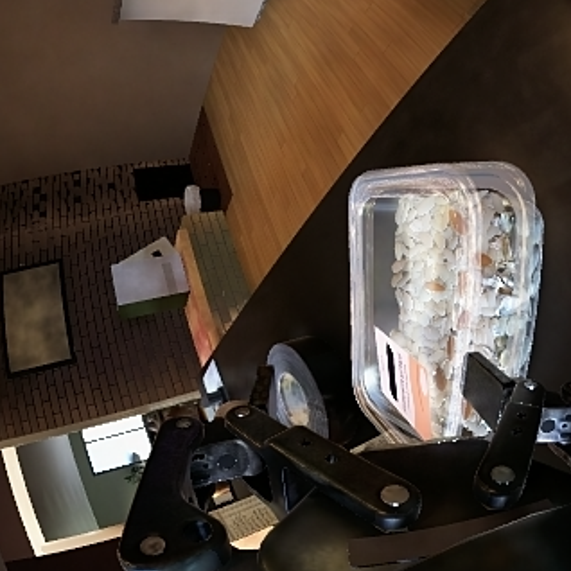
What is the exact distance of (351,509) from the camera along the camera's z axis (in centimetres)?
6.4

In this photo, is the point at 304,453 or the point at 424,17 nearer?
the point at 304,453

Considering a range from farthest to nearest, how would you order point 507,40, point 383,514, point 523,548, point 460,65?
point 460,65 > point 507,40 > point 383,514 > point 523,548

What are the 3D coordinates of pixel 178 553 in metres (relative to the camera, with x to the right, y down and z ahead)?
(-0.022, 0.051, 0.054)

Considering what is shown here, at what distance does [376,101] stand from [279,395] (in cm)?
118.6

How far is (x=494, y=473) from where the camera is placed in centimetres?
6.1

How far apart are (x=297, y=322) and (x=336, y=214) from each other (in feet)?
0.588

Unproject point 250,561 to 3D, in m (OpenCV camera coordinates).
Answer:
(-0.009, 0.057, 0.060)

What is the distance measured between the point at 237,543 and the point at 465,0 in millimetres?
1350

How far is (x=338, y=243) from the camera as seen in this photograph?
0.387m

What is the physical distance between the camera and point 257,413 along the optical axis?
10.5 centimetres

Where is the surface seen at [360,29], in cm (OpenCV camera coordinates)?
(27.9, -105.2, 120.0)

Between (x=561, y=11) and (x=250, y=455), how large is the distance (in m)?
0.291

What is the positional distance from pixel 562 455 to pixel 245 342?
64.5 centimetres

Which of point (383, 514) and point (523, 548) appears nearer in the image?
point (523, 548)

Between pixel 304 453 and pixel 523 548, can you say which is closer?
pixel 523 548

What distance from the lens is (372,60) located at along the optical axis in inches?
46.80

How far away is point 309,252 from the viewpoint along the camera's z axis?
442 mm

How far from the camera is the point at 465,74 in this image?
8.28 inches

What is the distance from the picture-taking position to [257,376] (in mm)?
139

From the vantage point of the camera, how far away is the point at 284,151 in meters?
1.877

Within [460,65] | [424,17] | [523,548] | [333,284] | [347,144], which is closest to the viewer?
[523,548]

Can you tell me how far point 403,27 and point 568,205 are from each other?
124.7 centimetres
